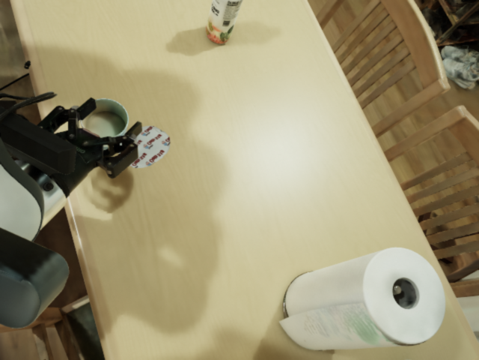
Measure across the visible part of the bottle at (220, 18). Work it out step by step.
Actual span: about 6.4 cm
Endpoints: (208, 15), (234, 23)
Span in the image = sqrt((234 - 208)^2 + (23 - 15)^2) = 27 px
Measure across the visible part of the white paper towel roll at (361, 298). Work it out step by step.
Actual span: about 13.2 cm
Endpoints: (359, 257), (364, 347)
Span in the image = sqrt((364 - 359)^2 + (347 - 257)^2) = 90 px
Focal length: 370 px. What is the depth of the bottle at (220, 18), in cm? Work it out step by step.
Distance from the camera = focal length * actual span / span in the image = 370 * 6.4 / 27 = 87.7 cm
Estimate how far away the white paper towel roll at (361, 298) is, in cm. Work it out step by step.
Distance from the camera = focal length * actual span / span in the image = 370 * 13.2 / 90 = 54.3 cm
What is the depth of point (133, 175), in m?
0.768
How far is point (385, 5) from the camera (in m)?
1.070
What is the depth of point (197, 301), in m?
0.717
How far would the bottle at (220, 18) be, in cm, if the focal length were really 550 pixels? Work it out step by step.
Distance from the camera = focal length * actual span / span in the image = 550 * 6.4 / 27 = 130.4 cm
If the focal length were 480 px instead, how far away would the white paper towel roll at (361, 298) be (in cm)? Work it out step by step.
Distance from the camera = focal length * actual span / span in the image = 480 * 13.2 / 90 = 70.4 cm
